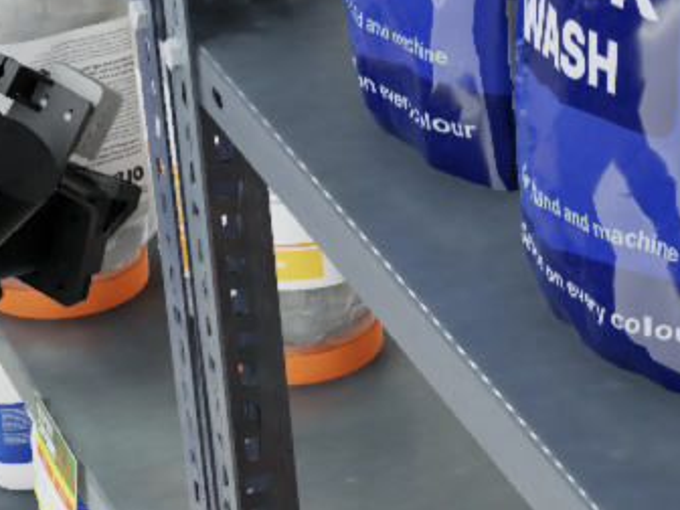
> What's the distance to the price tag at (61, 460) from the camera position? Tell me briefly.
Maybe 6.2 ft.
> What's the depth of the spot at (164, 353) in this frame? Answer in a sentence.
That's 6.5 ft.
> What's farther from the viewpoint: the spot at (205, 102) or the pouch at (626, 96)? Answer in a sentence.
That would be the spot at (205, 102).
